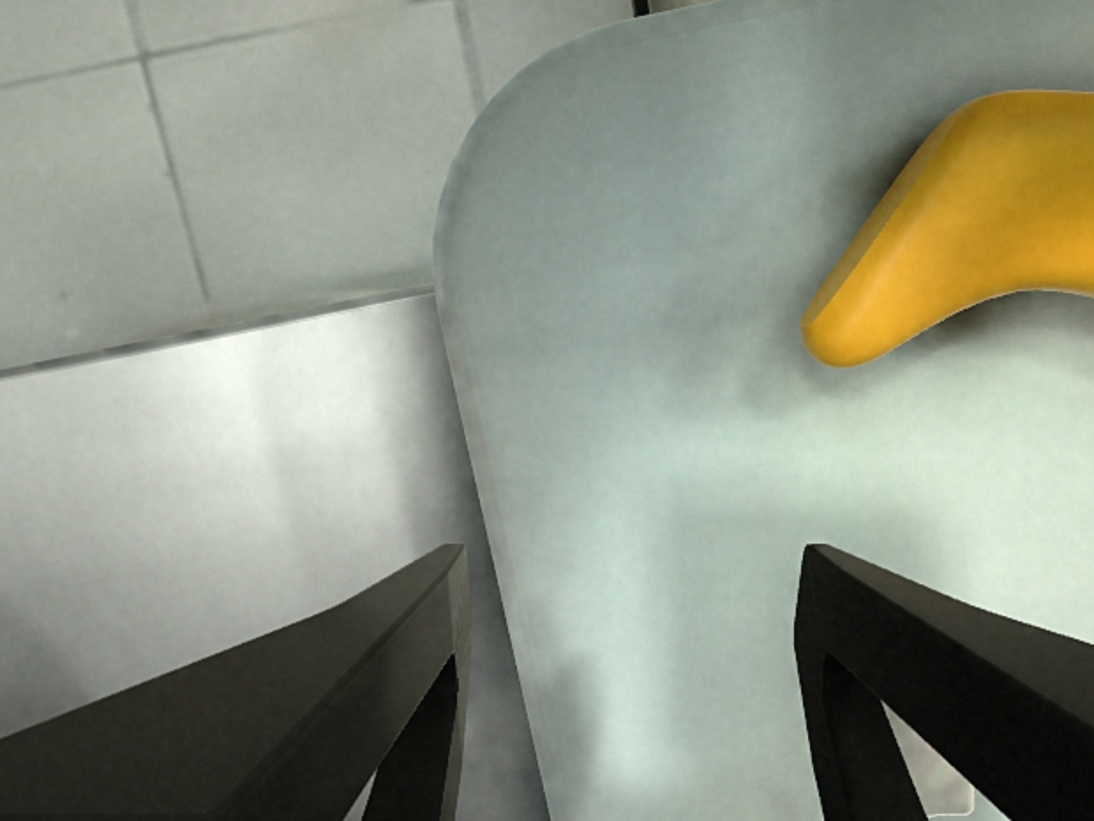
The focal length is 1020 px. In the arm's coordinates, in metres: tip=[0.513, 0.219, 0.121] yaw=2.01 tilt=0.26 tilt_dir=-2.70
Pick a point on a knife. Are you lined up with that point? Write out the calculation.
Knife: pixel (1041, 172)
Going straight down, the gripper lands at: (620, 502)
Error right in the picture ≈ 0.056 m
Error up in the picture ≈ 0.050 m
Picture right, in the arm's axes = (cos(yaw), sin(yaw)) = (cos(2.01), sin(2.01)) = (-0.425, 0.905)
Picture up, in the arm's axes = (-sin(yaw), cos(yaw)) = (-0.905, -0.425)
Move = error right × picture right + error up × picture up = 0.056 × (-0.425, 0.905) + 0.050 × (-0.905, -0.425) = (-0.069, 0.029) m
Goal = tip + move = (0.513, 0.219) + (-0.069, 0.029) = (0.444, 0.248) m
Length of the move = √((-0.069)² + 0.029²) = 0.075 m
Lined up (within 0.02 m)? 0.075 ≥ 0.02, so no
